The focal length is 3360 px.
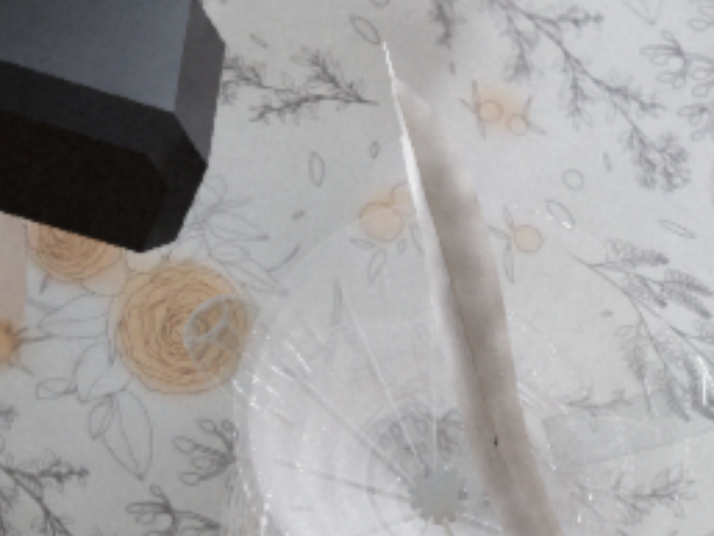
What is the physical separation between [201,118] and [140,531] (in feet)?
1.26

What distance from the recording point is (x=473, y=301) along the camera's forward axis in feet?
2.60

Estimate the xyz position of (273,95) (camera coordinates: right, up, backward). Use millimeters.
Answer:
(-24, 50, -979)

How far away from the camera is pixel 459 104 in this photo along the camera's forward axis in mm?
981

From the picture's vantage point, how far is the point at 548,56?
0.99 meters

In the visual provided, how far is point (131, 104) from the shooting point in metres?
0.56

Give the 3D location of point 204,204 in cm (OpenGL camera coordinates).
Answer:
(-4.4, 1.8, -96.9)

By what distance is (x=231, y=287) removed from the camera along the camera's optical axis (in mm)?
963

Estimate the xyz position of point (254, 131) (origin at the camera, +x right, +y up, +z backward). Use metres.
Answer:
(-0.030, 0.039, -0.976)

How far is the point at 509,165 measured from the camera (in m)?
0.98

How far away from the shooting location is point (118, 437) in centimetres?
94.9

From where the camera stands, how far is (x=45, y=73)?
0.56 meters

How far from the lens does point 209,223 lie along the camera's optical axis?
0.97 meters
